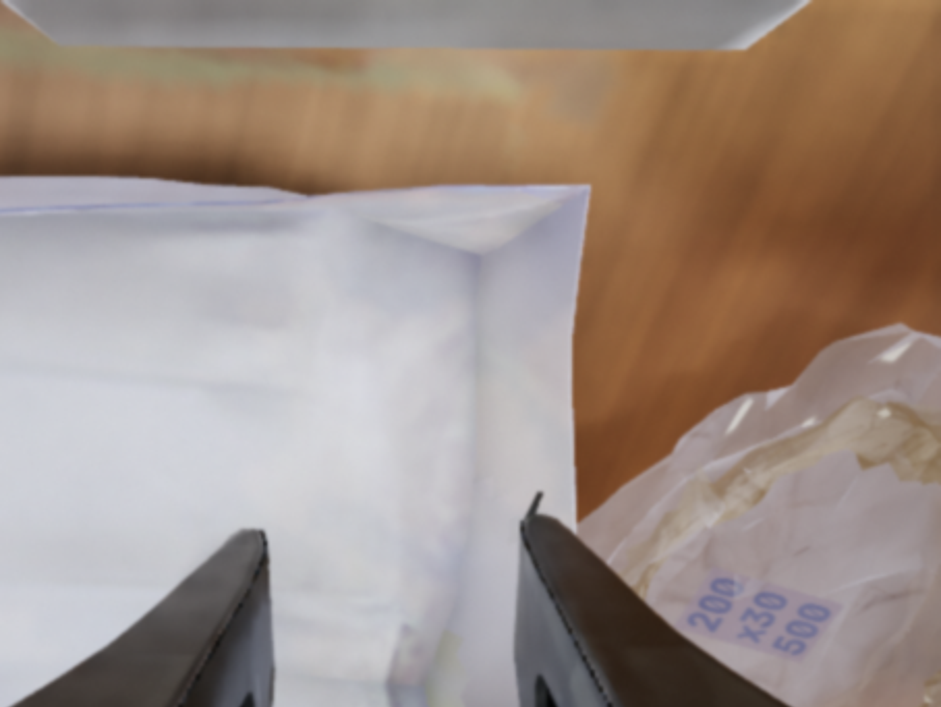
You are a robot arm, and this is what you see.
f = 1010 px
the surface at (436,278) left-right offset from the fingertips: 0.7 cm to the right
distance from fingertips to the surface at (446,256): 9.0 cm
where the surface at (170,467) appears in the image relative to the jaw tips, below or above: above
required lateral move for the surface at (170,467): left
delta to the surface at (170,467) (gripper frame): 4.8 cm to the left, then 4.4 cm down, then 8.5 cm forward
